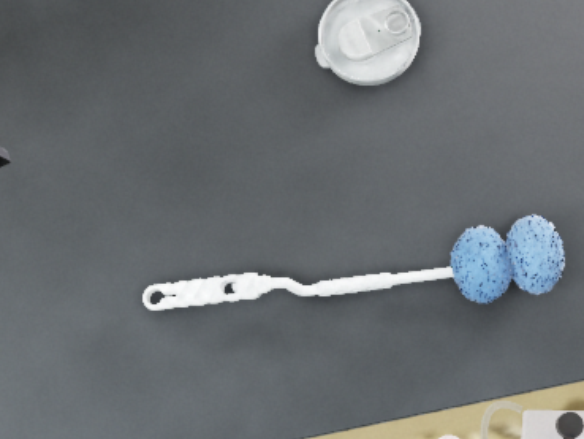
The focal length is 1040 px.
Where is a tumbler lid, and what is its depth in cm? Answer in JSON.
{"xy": [364, 38], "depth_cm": 89.6}
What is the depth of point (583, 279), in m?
0.875
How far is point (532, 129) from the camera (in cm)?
90.3
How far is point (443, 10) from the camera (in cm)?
92.4
